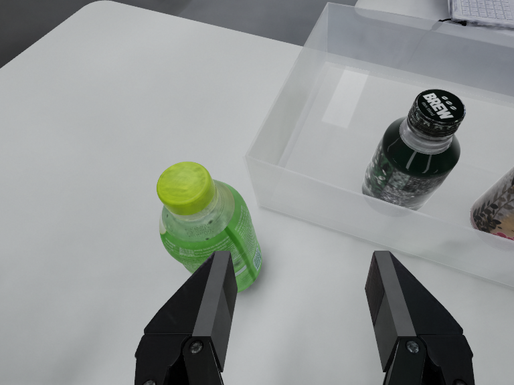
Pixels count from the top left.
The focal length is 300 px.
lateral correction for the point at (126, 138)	left
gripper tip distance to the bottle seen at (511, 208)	0.22m
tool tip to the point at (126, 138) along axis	0.25m
